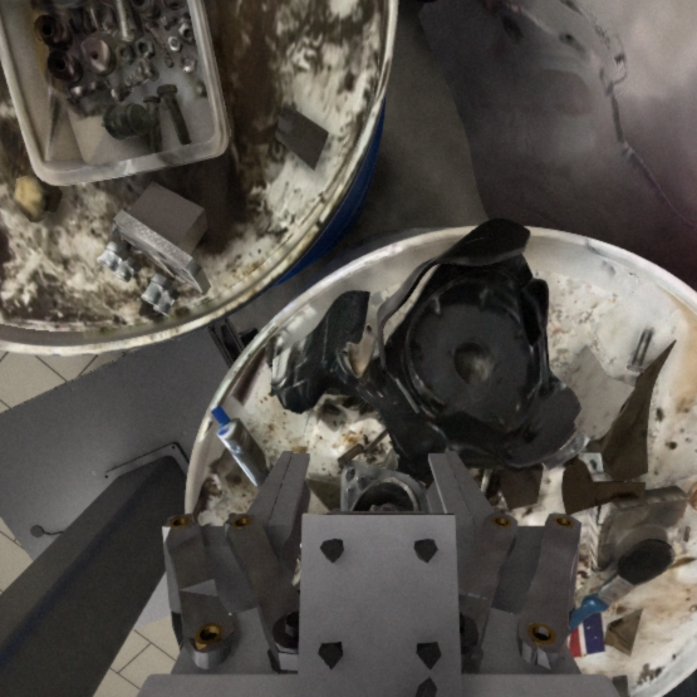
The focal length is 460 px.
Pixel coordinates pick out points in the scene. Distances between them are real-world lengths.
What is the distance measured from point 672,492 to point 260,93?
53.2 centimetres

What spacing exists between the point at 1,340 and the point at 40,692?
15.92 inches

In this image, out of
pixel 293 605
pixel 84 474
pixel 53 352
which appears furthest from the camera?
pixel 84 474

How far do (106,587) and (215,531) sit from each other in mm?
663

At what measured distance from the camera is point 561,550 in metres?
0.130

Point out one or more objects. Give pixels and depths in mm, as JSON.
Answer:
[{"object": "bolt", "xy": [157, 143], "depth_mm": 380}, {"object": "pointed brown scrap", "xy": [629, 453], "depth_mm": 444}, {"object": "black cover", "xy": [455, 335], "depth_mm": 355}, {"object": "gray pump flange", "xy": [177, 225], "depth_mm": 360}, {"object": "bushing", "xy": [42, 27], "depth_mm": 355}, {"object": "dark brown scrap", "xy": [579, 486], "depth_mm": 456}]

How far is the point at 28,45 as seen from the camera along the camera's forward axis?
355 mm

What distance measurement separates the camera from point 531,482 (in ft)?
1.479

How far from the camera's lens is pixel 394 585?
0.079 metres

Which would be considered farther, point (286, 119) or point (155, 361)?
point (155, 361)

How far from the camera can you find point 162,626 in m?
1.590

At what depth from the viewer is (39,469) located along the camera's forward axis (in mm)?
982

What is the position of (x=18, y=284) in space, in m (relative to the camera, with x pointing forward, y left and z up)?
(0.430, 0.300, 0.058)

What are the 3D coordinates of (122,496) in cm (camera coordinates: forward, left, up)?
(82.5, 39.5, -26.0)

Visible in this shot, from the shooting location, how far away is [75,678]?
573 mm

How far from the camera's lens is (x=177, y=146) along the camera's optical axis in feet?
1.273

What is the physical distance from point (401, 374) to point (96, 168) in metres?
0.279

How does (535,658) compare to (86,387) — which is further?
(86,387)
